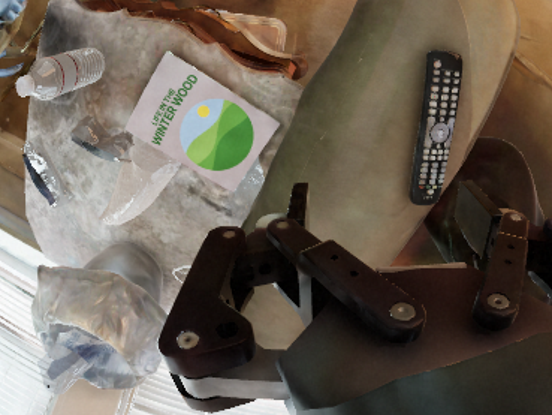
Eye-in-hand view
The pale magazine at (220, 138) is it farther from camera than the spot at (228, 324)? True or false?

True.

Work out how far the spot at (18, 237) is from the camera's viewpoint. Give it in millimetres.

Approximately 825mm.

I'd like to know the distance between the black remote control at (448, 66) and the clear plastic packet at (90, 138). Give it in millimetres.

Approximately 583mm.

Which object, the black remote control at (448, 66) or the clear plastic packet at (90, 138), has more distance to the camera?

The clear plastic packet.

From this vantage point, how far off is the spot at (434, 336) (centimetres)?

Approximately 7.0cm.

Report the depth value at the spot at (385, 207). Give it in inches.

Approximately 18.2in.

